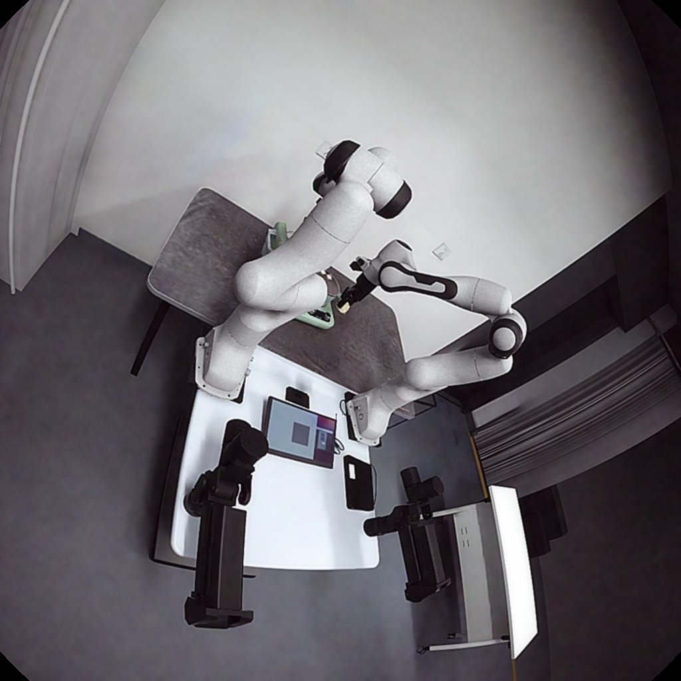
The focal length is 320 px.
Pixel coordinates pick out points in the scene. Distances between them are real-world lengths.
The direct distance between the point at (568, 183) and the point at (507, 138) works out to 51.1 centimetres.
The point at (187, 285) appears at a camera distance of 99.1 centimetres.
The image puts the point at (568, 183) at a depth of 132.7 centimetres.
